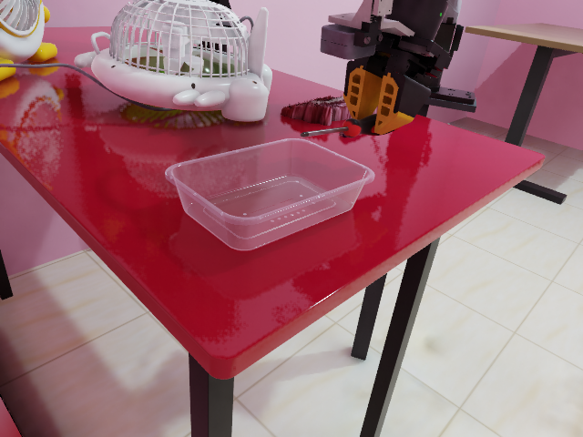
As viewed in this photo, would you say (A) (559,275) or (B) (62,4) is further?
(A) (559,275)

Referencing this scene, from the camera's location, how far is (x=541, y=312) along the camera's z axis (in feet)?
4.851

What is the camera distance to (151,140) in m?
0.546

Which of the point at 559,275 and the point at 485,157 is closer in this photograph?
the point at 485,157

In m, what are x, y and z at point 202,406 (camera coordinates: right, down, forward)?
(-0.082, 0.174, 0.414)

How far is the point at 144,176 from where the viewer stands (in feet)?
1.509

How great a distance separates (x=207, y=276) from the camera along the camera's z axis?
12.87 inches

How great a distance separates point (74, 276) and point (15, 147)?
3.413ft

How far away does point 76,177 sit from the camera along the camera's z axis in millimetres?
443

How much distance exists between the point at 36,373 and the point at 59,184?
34.60 inches

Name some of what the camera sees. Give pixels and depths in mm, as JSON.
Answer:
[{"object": "striped cloth", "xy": [306, 112], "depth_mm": 663}, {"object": "clear plastic container", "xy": [208, 195], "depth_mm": 428}, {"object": "white animal shaped fan", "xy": [246, 85], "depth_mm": 608}]

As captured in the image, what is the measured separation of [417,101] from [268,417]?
846mm

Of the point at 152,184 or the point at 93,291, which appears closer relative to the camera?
the point at 152,184

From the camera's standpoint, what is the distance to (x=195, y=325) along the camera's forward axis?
11.13 inches

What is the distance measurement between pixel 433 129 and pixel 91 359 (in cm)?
99.6

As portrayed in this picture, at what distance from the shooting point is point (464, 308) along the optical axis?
1462 mm

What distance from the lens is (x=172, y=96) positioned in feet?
1.888

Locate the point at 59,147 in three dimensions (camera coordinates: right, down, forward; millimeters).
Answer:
(-261, -79, 502)
